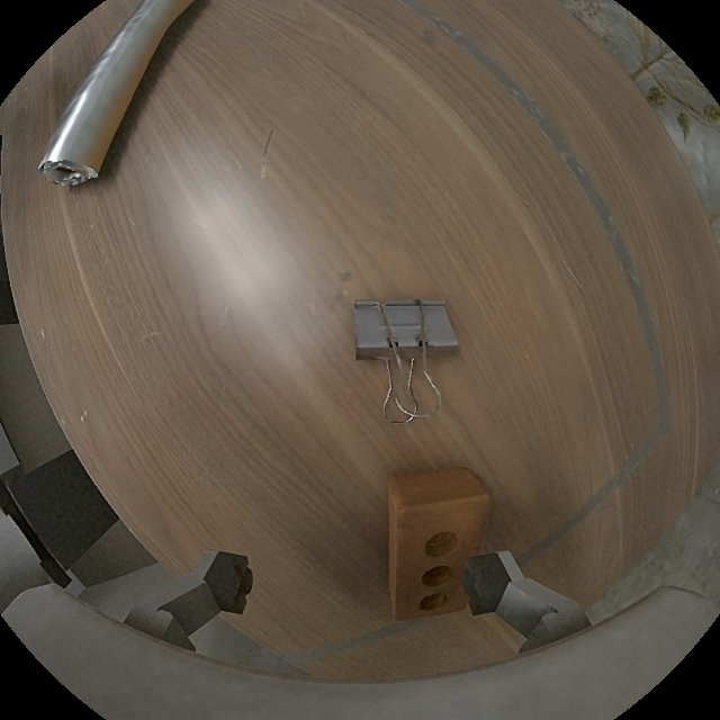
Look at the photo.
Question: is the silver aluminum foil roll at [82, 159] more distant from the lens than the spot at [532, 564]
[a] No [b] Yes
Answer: [a] No

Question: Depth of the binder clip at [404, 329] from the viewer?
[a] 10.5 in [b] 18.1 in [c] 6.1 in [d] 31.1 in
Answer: [c] 6.1 in

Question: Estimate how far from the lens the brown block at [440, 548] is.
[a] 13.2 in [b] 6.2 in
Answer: [b] 6.2 in

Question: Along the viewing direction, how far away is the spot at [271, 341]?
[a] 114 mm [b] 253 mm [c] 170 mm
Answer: [c] 170 mm

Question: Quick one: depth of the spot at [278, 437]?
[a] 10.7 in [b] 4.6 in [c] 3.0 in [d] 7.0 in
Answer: [d] 7.0 in

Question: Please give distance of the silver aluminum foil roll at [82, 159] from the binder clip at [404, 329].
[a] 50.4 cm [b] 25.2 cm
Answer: [b] 25.2 cm

